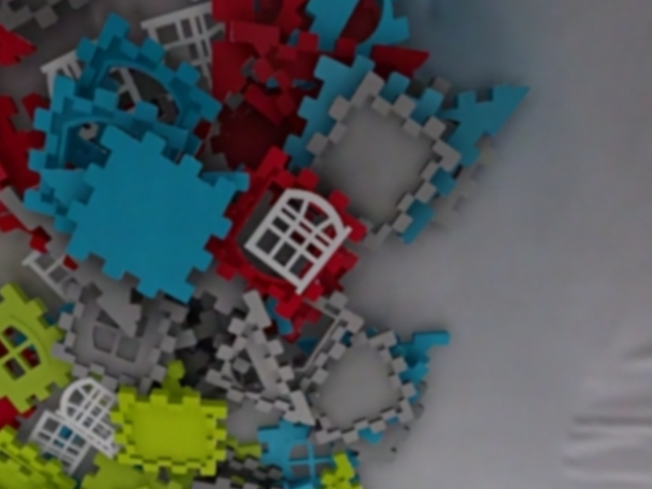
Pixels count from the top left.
What's the 3D distance the spot at pixel [249, 139] to the grey gable tile at [271, 381], in centimeters? Leave out the unit.
11
What's the 3D distance the spot at pixel [283, 8] to the spot at pixel [331, 80], in centimeters? Leave out the unit.
3
What's the 3D distance the spot at pixel [299, 383] to the spot at pixel [64, 58], in centimeters? Leave out the unit.
16
